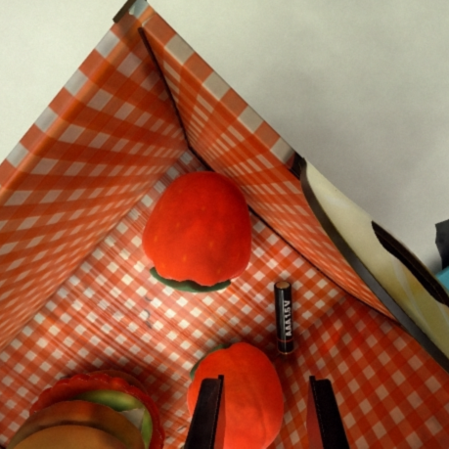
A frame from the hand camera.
(1) Fingertips: closer than 9 cm to the red plush fruit seen at (197, 218)? Return a boolean.
Solution: True
(2) wrist cam: the point at (198, 216) above or below the jaws' center line, how far
Measure in centimeters. A rough figure will do.
Solution: 5 cm up
(3) What's the approach distance from the fingertips to the battery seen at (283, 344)? Measure in centimeters. A rough figure will do.
Solution: About 7 cm
(4) Suppose you drive the end effector forward by 7 cm. Would you still come up short of the point at (198, 216)? Return a boolean.
Solution: False
(5) The point at (443, 397): how far in front of the fingers, along the direction the hand points? Measure in centimeters. A rough figure will do.
Solution: About 2 cm
(6) On which side, left or right, of the fingers is the battery?
Solution: Right
(7) For the point at (443, 397), what's the left/right correction for the gripper? Measure in centimeters. A rough figure will do.
Solution: 7 cm to the right
